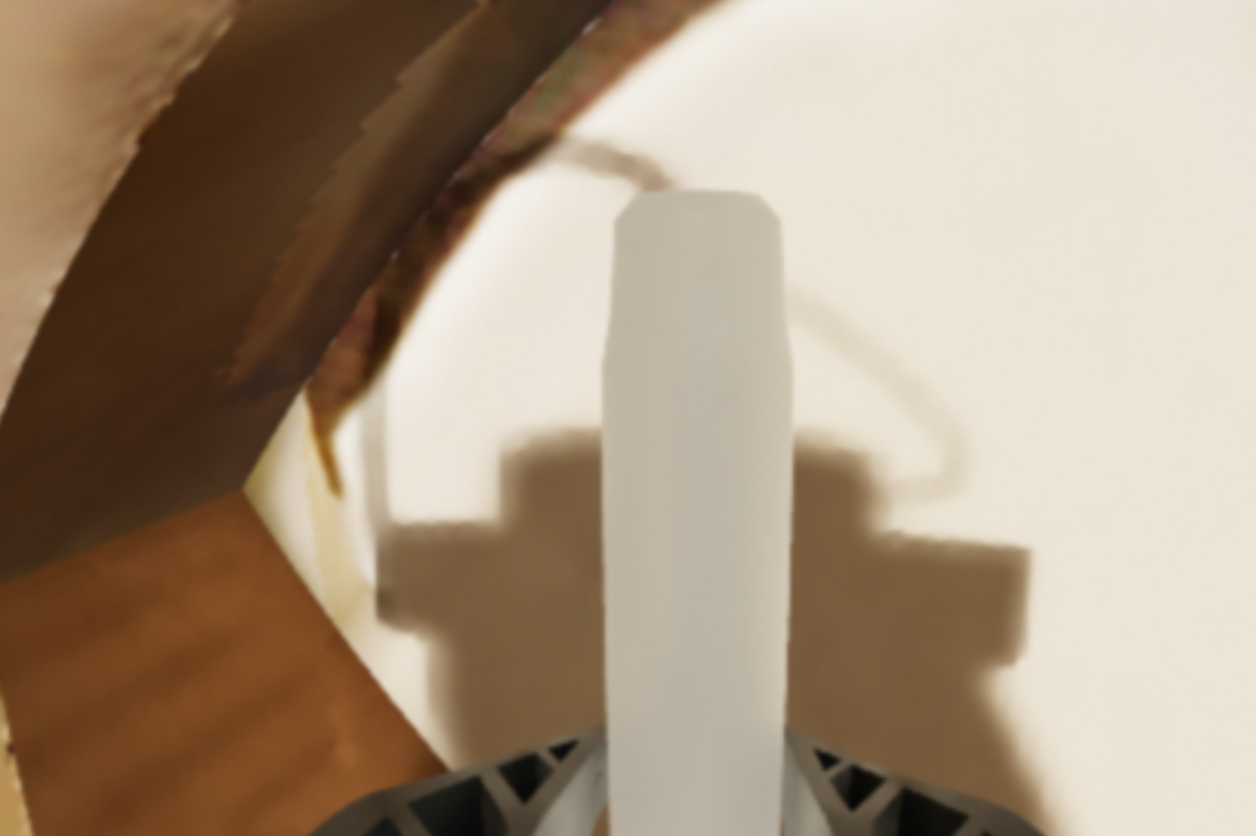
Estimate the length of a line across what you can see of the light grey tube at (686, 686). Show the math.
Real span ≈ 1.8 cm
Edge pixels: (605, 686), (786, 686)
Span in pixels = 786 - 605 = 181 px
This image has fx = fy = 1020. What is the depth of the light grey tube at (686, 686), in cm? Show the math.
Depth = focal length × real span / span in pixels = 1020 × 1.8 / 181 = 10.1 cm
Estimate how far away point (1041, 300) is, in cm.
21.1
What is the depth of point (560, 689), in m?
0.243
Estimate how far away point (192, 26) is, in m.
0.069
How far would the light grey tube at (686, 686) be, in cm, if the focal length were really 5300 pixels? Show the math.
Depth = focal length × real span / span in pixels = 5300 × 1.8 / 181 = 52.7 cm
